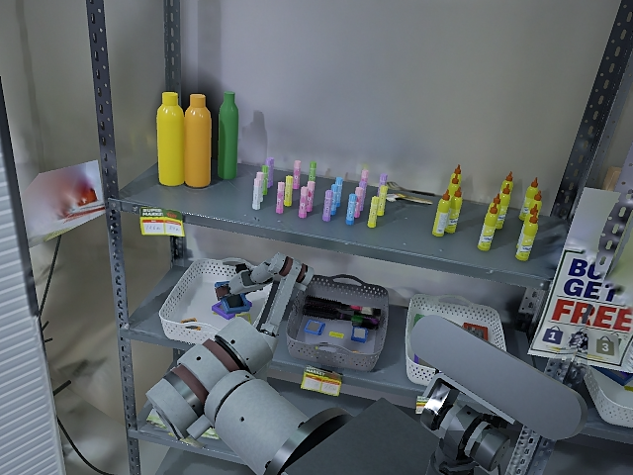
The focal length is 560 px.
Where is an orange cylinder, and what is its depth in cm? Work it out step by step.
Location: (192, 149)
Edge pixels: (197, 94), (197, 187)
Span in pixels = 187 - 94 = 93 px
True span ≈ 23.5 cm
Depth = focal length × true span / span in pixels = 560 × 23.5 / 93 = 141.5 cm
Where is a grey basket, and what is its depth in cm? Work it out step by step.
Location: (332, 338)
Edge pixels: (291, 310), (386, 329)
Span in pixels = √((386 - 291)² + (329 - 310)²) = 97 px
True span ≈ 27.4 cm
Depth = focal length × true span / span in pixels = 560 × 27.4 / 97 = 158.2 cm
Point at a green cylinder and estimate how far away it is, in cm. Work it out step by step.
Location: (228, 113)
Edge pixels: (227, 178), (229, 91)
Span in pixels = √((229 - 227)² + (178 - 91)²) = 87 px
True span ≈ 23.2 cm
Depth = focal length × true span / span in pixels = 560 × 23.2 / 87 = 149.3 cm
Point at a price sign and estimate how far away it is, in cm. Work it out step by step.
Location: (332, 384)
Edge pixels: (302, 376), (341, 384)
Span in pixels = √((341 - 302)² + (384 - 376)²) = 40 px
True span ≈ 10.3 cm
Depth = focal length × true span / span in pixels = 560 × 10.3 / 40 = 144.2 cm
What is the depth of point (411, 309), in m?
1.674
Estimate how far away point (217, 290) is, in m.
1.434
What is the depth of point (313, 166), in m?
1.476
